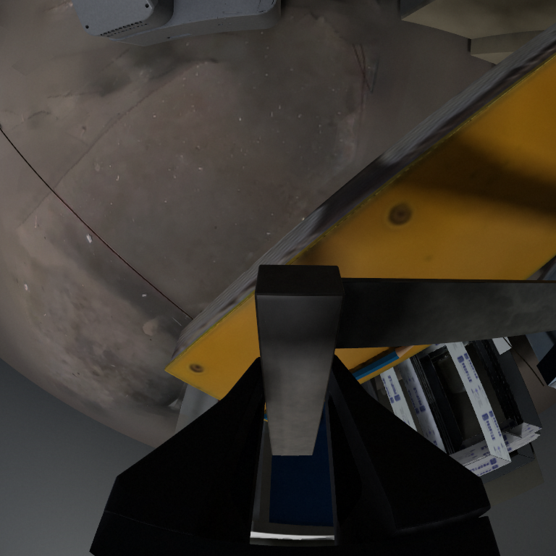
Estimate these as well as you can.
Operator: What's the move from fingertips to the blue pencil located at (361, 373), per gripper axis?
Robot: I'd say 4.5 centimeters right, 6.6 centimeters down and 5.8 centimeters forward.
